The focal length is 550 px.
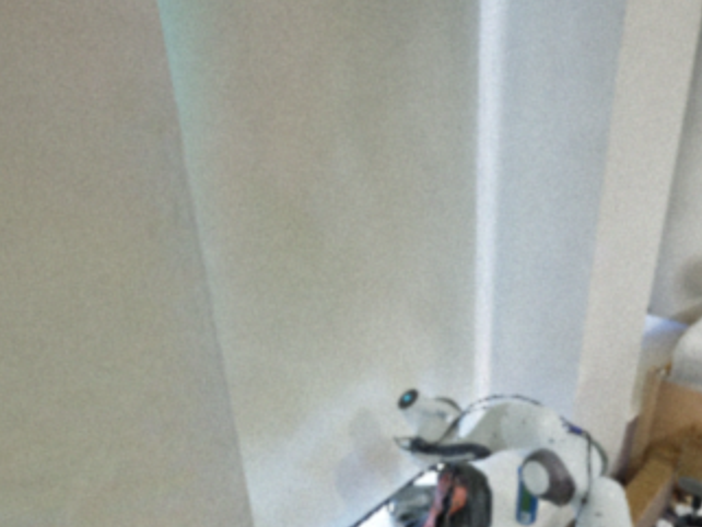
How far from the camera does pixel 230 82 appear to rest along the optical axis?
123.4 cm

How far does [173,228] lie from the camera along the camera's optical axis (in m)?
0.775

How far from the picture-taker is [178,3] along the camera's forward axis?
1146 millimetres

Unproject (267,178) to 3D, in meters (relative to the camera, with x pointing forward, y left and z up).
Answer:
(1.321, 0.170, 0.170)

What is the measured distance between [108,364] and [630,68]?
4.919 ft

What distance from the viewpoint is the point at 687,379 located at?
208.4 centimetres

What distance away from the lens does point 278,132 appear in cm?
132.6

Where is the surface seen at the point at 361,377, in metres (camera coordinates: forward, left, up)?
(1.598, -0.048, -0.359)

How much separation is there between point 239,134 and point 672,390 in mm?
1956

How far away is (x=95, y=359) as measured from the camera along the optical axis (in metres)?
0.736

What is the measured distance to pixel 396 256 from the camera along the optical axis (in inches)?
64.75

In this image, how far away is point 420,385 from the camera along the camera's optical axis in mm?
1809

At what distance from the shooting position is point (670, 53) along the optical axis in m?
1.670

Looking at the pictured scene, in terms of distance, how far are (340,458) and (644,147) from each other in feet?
4.470

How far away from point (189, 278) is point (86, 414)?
219mm

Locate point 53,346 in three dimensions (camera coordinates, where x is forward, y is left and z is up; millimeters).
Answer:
(704, 347, -113)
